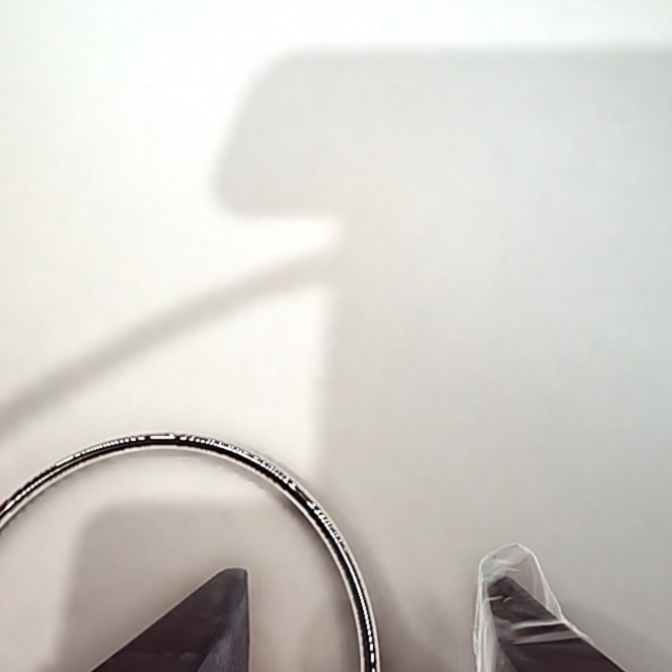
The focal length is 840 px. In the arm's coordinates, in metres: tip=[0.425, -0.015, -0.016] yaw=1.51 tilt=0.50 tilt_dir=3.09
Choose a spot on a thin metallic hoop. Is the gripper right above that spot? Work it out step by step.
Thin metallic hoop: pixel (104, 451)
Going straight down, the gripper lands at: (364, 621)
Gap right in the picture: about -0.032 m
Gap up in the picture: about 0.019 m
Picture right, in the arm's axes = (cos(yaw), sin(yaw)) = (cos(1.51), sin(1.51)) = (0.061, 0.998)
Picture up, in the arm's axes = (-sin(yaw), cos(yaw)) = (-0.998, 0.061)
Move = gap right * picture right + gap up * picture up = -0.032 * (0.061, 0.998) + 0.019 * (-0.998, 0.061) = (-0.021, -0.031) m
Goal = tip + move = (0.425, -0.015) + (-0.021, -0.031) = (0.404, -0.046) m
Distance to move = sqrt((-0.021)^2 + (-0.031)^2) = 0.037 m
Lined up (within 0.02 m)? 0.037 >= 0.02, so no
